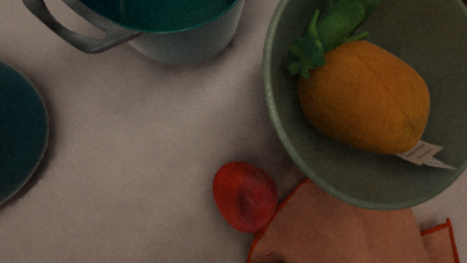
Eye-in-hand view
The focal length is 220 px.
the red fruit real width (centimetres): 5
the green toy near x=358, y=9–the red fruit near x=243, y=204 distance (centimetres): 15
the yellow-orange food range from camera (centimetres): 14
